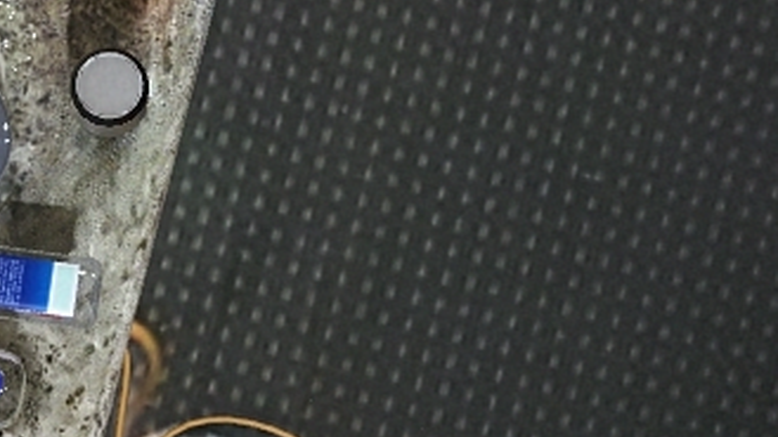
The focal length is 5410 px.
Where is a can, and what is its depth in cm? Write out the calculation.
Pixel: (95, 81)
Opposite edges: (71, 92), (148, 92)
Size in pixels = 148 − 71 = 77 px
Real size ≈ 6.4 cm
Distance from the camera = focal length × real size / size in pixels = 5410 × 6.4 / 77 = 449.7 cm
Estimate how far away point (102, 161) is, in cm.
459.8
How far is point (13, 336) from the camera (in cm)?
458.3
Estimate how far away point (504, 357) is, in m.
5.544
